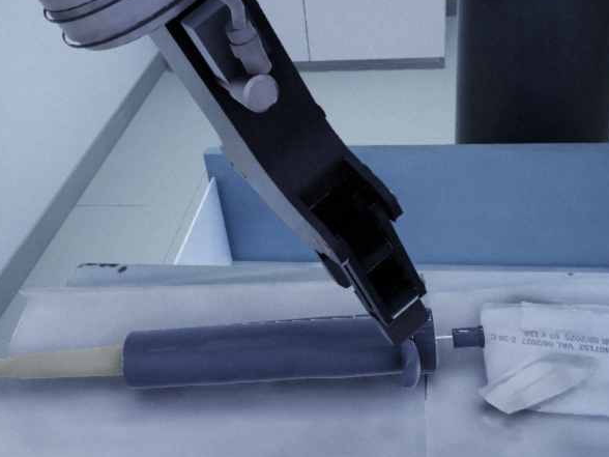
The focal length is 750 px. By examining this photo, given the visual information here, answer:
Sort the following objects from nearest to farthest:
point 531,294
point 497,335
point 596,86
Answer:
point 497,335 < point 531,294 < point 596,86

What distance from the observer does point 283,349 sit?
1.059 ft

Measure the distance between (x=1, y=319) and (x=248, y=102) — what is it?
1.56 metres

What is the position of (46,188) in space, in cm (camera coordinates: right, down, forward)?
(-61.8, -9.7, 179.8)

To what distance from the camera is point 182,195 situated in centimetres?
191.1

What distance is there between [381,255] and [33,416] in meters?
0.19

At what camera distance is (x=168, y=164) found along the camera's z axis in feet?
6.70

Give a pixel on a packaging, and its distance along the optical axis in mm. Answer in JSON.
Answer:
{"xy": [561, 317], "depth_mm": 343}

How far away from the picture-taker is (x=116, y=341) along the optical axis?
37.2cm

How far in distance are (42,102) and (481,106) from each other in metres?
1.43

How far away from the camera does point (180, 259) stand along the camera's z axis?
1.628ft

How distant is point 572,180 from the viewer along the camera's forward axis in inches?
20.56

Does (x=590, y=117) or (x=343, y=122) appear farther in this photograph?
(x=343, y=122)

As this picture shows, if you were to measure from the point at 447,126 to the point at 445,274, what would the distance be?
171.2 centimetres

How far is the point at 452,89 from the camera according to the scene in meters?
2.21

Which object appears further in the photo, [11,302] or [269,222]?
[11,302]

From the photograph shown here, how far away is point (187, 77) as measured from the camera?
229 mm

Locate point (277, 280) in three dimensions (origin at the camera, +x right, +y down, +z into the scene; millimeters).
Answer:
(-15, 28, 400)
